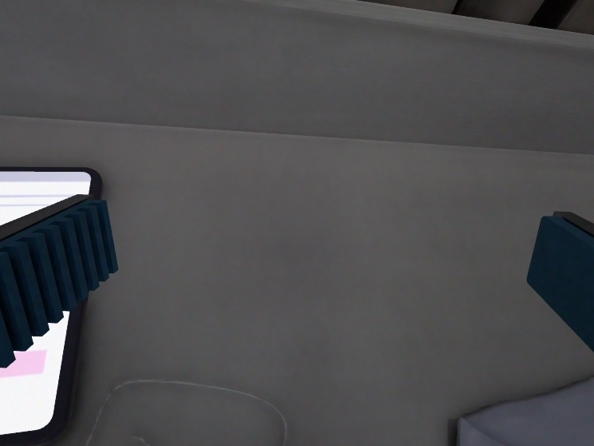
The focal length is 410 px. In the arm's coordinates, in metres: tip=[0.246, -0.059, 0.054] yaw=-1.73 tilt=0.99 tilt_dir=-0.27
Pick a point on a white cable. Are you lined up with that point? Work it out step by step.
White cable: pixel (273, 406)
Where the gripper would land, going straight down: (269, 397)
Gap right in the image ≈ 0.003 m
Gap up in the image ≈ -0.005 m
Image right, in the arm's axes = (cos(yaw), sin(yaw)) = (cos(-1.73), sin(-1.73)) = (-0.159, -0.987)
Image up, in the arm's axes = (-sin(yaw), cos(yaw)) = (0.987, -0.159)
Move = gap right * image right + gap up * image up = 0.003 * (-0.159, -0.987) + (-0.005) * (0.987, -0.159) = (-0.005, -0.002) m
Goal = tip + move = (0.246, -0.059) + (-0.005, -0.002) = (0.241, -0.061) m
Distance to move = sqrt((-0.005)^2 + (-0.002)^2) = 0.005 m
Lined up (within 0.02 m)? 0.005 < 0.02, so yes
